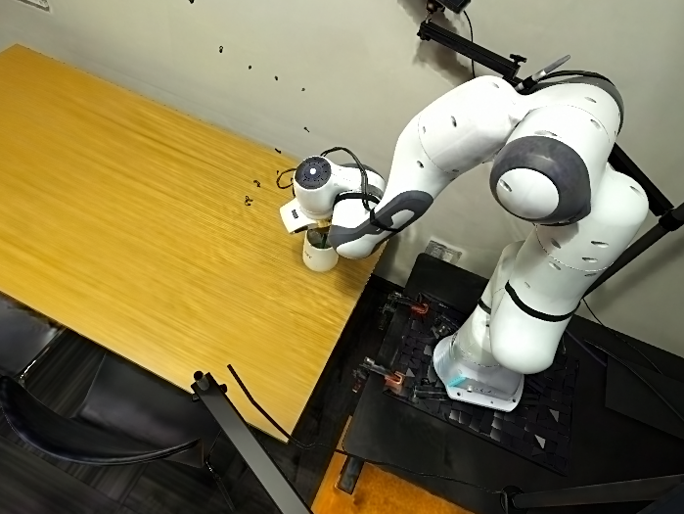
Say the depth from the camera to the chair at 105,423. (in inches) 46.5 in.
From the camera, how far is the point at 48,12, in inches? 60.3 in.
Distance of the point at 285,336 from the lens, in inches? 40.5 in.
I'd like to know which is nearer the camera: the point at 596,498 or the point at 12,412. The point at 596,498.
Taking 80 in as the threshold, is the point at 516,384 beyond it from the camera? No.
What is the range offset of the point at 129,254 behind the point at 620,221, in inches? 24.7 in.
